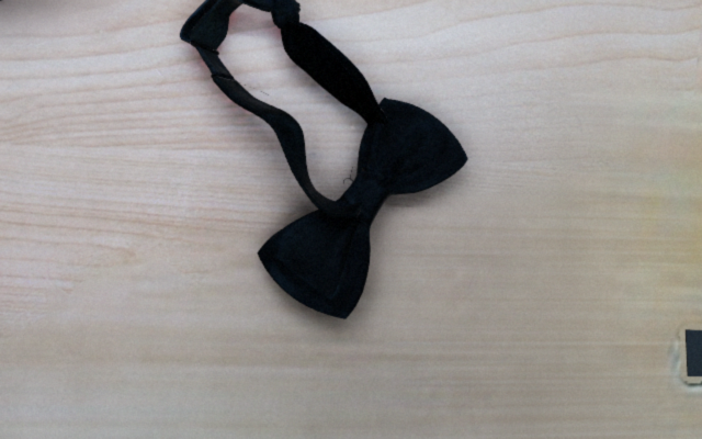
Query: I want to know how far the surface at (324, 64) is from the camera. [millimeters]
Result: 238 millimetres
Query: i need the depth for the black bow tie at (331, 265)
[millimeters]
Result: 221 millimetres
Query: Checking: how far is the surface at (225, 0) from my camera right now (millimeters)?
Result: 240 millimetres
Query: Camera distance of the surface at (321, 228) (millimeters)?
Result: 226 millimetres
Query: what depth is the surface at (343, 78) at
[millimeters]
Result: 237 millimetres
